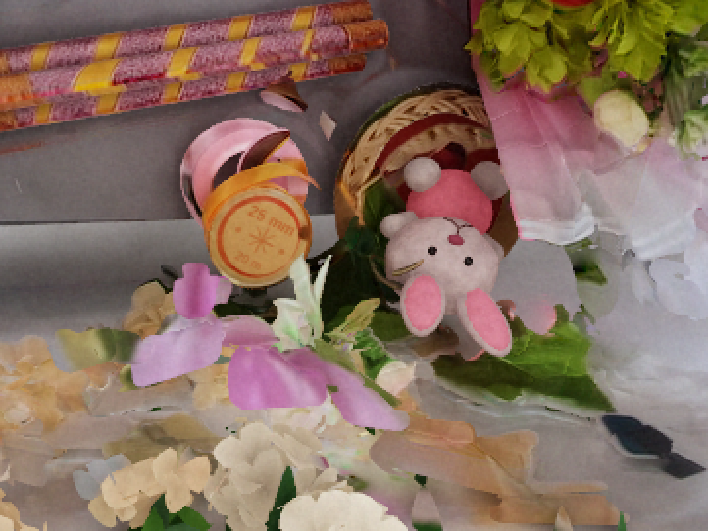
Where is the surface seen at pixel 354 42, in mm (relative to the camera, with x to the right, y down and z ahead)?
(-1, -135, 490)

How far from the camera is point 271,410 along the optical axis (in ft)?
1.322

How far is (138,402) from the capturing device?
16.18 inches

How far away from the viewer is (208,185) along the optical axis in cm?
46.6

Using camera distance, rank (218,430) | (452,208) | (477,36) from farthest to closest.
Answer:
(452,208), (477,36), (218,430)

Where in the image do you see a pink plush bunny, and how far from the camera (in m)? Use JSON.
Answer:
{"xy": [440, 212], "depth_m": 0.507}

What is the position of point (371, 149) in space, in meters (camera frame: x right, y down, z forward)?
(0.009, -0.071, 0.495)

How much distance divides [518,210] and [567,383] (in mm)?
121

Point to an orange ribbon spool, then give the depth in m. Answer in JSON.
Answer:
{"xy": [244, 249], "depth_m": 0.464}

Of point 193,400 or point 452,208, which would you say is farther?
point 452,208

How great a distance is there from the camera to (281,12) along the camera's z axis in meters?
0.485

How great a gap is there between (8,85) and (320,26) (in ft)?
0.615

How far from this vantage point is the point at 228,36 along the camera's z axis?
18.57 inches

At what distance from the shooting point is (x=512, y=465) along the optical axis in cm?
37.3

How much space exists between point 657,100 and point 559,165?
5.7 cm

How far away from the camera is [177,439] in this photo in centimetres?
38.1

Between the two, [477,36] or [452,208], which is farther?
[452,208]

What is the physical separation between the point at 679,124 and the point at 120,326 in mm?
333

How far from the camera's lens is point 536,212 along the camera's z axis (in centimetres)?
41.7
